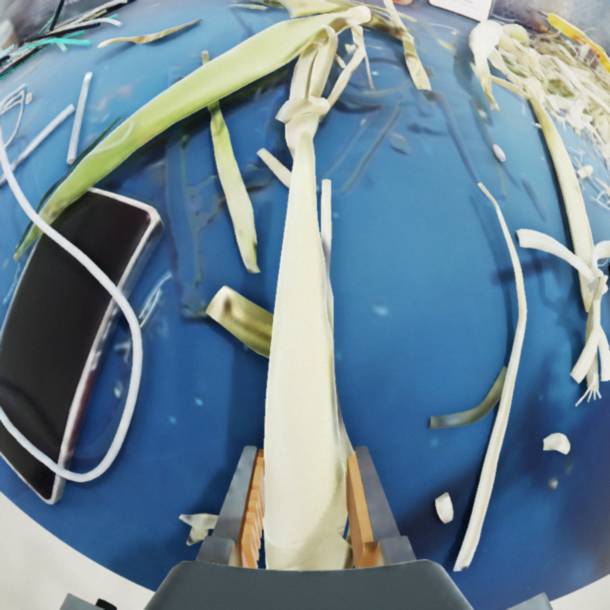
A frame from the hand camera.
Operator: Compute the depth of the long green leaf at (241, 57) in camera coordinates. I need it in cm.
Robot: ~13.9cm
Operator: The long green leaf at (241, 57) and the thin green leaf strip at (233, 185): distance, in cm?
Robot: ~9.3cm
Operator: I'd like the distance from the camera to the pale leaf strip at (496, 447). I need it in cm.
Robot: ~11.1cm
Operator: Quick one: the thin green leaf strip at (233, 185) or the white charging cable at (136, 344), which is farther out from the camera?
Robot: The thin green leaf strip
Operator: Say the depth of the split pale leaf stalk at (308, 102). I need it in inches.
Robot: ~4.7in
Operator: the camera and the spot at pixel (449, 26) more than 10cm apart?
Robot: Yes
